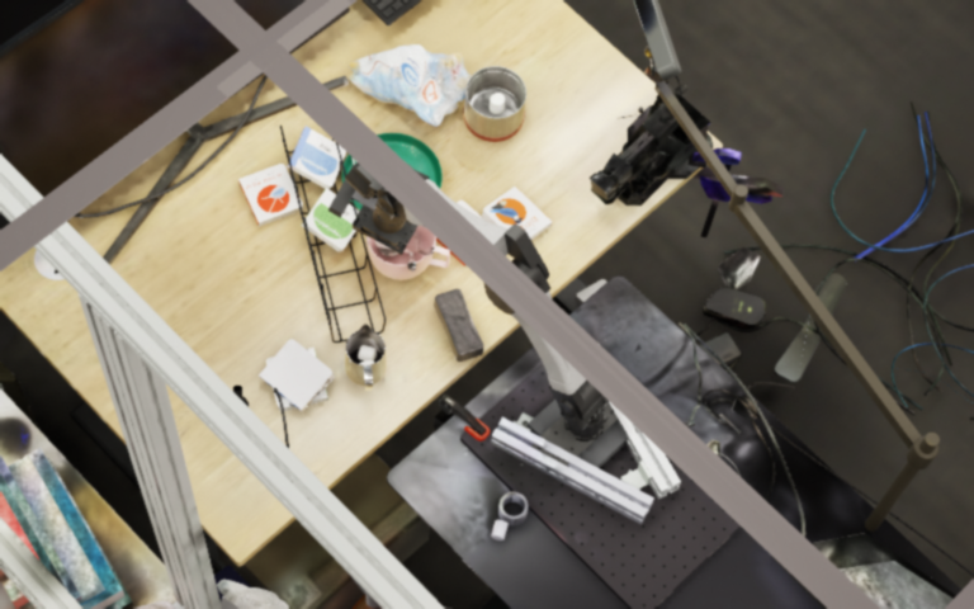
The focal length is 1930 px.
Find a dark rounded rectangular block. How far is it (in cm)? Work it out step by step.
Position in the image: (462, 348)
Edges: (445, 292), (471, 357)
Apparent span = √((471 - 445)² + (357 - 292)²) = 70 px
Actual span ≈ 12.9 cm
Depth = focal length × actual span / apparent span = 1930 × 12.9 / 70 = 355.7 cm
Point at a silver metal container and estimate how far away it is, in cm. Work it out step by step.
Position in the image: (514, 105)
Edges: (491, 141), (497, 66)
Apparent span = √((497 - 491)² + (141 - 66)²) = 75 px
Actual span ≈ 14.2 cm
Depth = focal length × actual span / apparent span = 1930 × 14.2 / 75 = 365.4 cm
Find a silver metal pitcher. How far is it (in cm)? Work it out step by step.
Position in the image: (377, 373)
Edges: (348, 376), (382, 338)
Apparent span = √((382 - 348)² + (376 - 338)²) = 51 px
Actual span ≈ 9.2 cm
Depth = focal length × actual span / apparent span = 1930 × 9.2 / 51 = 348.2 cm
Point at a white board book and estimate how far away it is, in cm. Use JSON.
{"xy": [264, 199], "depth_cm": 355.0}
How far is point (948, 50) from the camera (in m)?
4.689
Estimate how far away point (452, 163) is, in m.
3.620
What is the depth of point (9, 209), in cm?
219.9
